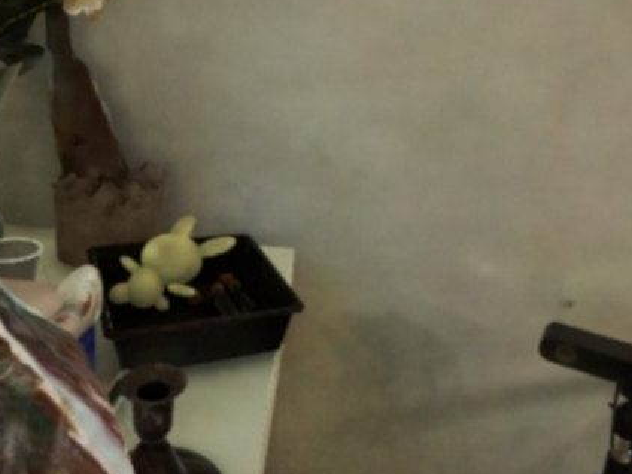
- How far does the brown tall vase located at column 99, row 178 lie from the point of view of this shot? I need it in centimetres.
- ~72.5 cm
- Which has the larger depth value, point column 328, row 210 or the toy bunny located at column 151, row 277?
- Point column 328, row 210
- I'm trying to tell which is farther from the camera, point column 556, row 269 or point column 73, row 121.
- Point column 556, row 269
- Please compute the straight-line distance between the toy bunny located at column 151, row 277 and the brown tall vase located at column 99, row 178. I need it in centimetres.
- ~15.7 cm
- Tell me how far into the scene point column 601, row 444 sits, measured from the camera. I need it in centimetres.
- ~93.4 cm
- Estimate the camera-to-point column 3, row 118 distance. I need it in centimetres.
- ~77.3 cm
